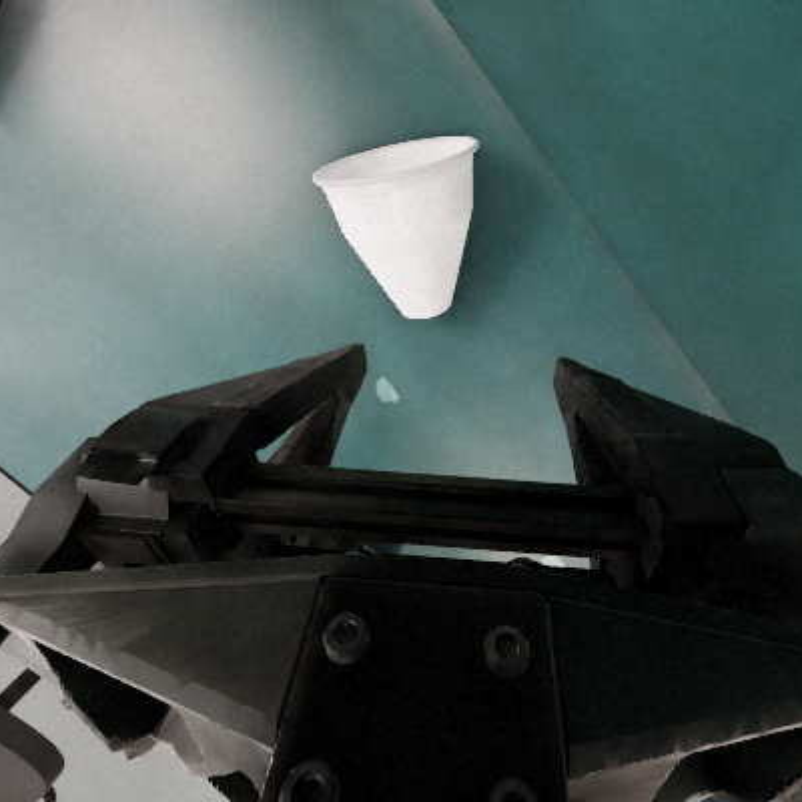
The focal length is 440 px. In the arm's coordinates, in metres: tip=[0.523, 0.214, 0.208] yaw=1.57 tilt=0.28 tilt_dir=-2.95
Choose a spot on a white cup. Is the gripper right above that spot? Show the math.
White cup: pixel (422, 233)
Going straight down, the gripper lands at: (474, 301)
Gap right in the image ≈ -0.023 m
Gap up in the image ≈ 0.040 m
Image right, in the arm's axes = (cos(yaw), sin(yaw)) = (cos(1.57), sin(1.57)) = (0.001, 1.000)
Image up, in the arm's axes = (-sin(yaw), cos(yaw)) = (-1.000, 0.001)
Move = gap right × image right + gap up × image up = -0.023 × (0.001, 1.000) + 0.040 × (-1.000, 0.001) = (-0.040, -0.023) m
New position = tip + move = (0.523, 0.214) + (-0.040, -0.023) = (0.483, 0.191) m
Distance to move = √((-0.040)² + (-0.023)²) = 0.046 m
Lined up (within 0.02 m)? 0.046 ≥ 0.02, so no
